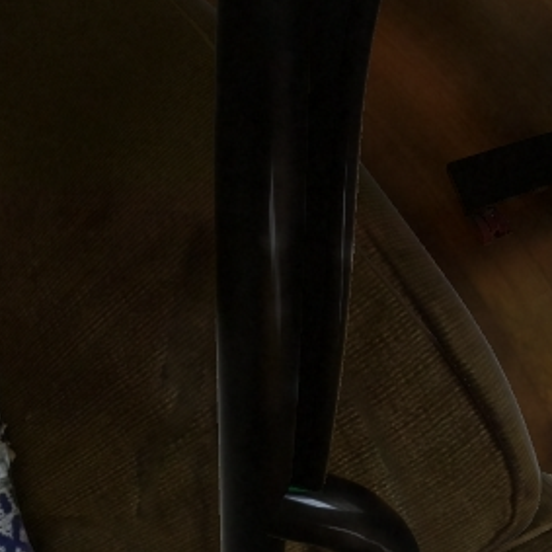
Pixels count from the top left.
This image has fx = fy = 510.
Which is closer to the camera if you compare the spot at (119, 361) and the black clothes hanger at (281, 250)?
black clothes hanger at (281, 250)
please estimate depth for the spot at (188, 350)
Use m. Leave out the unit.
0.317
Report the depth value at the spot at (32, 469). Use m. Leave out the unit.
0.347
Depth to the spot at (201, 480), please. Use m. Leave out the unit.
0.309
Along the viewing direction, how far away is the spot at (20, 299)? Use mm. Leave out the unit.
358
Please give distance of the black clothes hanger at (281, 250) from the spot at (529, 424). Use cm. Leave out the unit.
79.3
